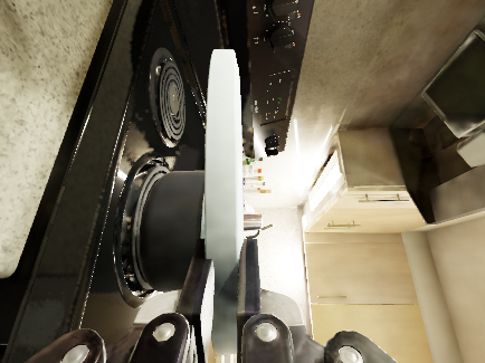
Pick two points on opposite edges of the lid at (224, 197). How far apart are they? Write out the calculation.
Real span ≈ 14.0 cm
Opposite edges: (224, 49), (224, 356)
Span in pixels = 356 − 49 = 307 px
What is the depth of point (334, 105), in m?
1.003
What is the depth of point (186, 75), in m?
0.621
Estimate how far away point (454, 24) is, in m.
0.680
